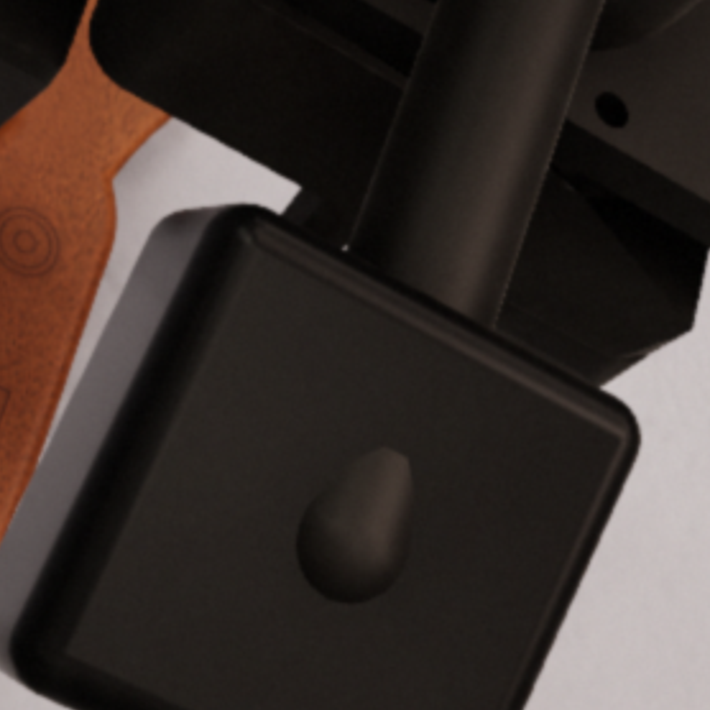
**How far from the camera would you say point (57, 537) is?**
Approximately 19.3 cm.

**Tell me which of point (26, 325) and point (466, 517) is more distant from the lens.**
Point (26, 325).

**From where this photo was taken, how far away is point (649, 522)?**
Approximately 41.3 cm.

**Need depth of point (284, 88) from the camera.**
Approximately 24.9 cm.

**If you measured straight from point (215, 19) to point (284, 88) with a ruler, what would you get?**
Approximately 1.2 cm.

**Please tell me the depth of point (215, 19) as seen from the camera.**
Approximately 24.1 cm.

